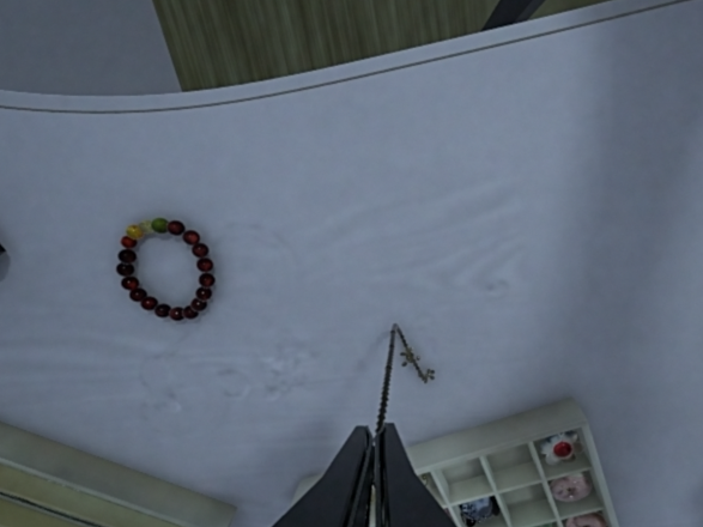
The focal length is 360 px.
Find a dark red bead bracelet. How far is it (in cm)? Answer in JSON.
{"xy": [133, 232], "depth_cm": 23.3}
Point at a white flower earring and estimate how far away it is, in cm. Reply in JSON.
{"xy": [567, 444], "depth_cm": 26.5}
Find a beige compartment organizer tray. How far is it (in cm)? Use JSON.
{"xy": [522, 480], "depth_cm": 27.5}
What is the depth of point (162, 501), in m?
0.295
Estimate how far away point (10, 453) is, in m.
0.279
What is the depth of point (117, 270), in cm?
24.0
